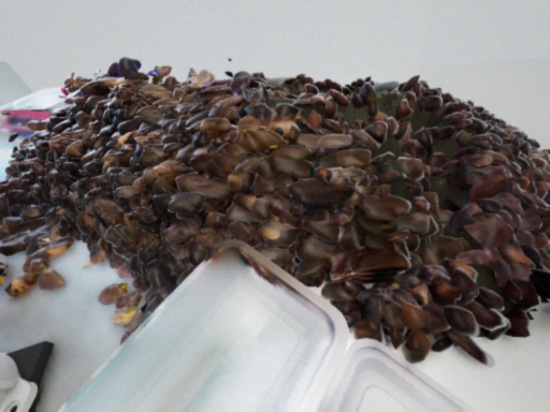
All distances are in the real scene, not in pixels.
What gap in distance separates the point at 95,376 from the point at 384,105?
53.1 centimetres

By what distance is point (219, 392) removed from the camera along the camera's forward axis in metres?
0.168

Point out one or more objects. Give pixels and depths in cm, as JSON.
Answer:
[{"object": "mushroom", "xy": [261, 177], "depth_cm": 33.9}]

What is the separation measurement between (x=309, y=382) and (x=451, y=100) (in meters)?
0.571

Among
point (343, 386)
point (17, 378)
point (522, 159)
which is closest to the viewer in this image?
point (343, 386)

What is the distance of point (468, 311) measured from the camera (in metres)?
0.258

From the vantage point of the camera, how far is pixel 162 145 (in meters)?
0.372

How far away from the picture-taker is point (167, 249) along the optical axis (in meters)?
0.331

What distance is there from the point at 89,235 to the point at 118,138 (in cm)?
18.5

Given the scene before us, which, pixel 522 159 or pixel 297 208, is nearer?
pixel 297 208

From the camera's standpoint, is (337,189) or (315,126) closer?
(337,189)

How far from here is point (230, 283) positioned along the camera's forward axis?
216mm

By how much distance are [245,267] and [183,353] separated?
8.4 cm

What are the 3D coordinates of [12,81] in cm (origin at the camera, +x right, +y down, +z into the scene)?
(-107.2, -51.1, 90.6)

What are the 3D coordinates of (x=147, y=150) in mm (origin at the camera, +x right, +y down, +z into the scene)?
(-206, -90, 360)

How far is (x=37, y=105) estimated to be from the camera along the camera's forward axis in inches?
30.56

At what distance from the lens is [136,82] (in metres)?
0.462

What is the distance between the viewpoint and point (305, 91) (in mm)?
499
